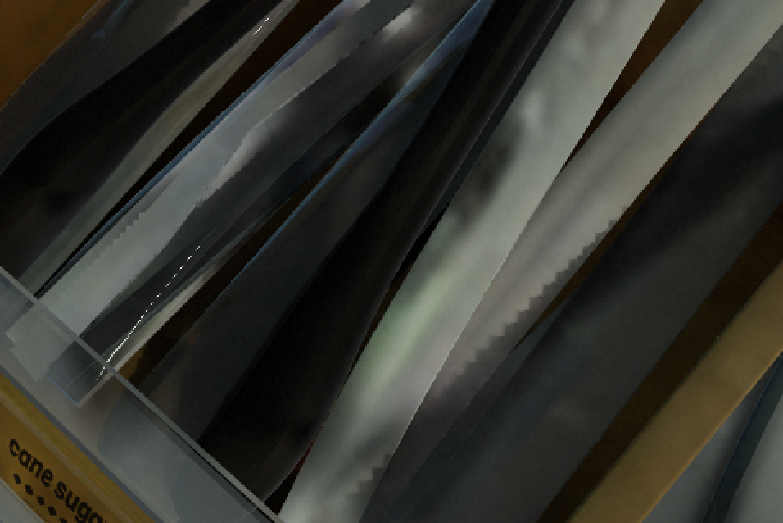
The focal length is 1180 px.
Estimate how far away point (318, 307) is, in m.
0.220
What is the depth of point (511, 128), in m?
0.225
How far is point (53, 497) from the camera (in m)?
0.359
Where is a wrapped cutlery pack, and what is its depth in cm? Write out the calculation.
Pixel: (259, 140)
Opposite edges: (291, 49), (367, 127)
Apparent size = √((367 - 291)² + (127 - 49)²) = 109 px
Actual size ≈ 2.4 cm
Distance from the camera = focal length · actual size / apparent size = 1180 · 2.4 / 109 = 26.0 cm
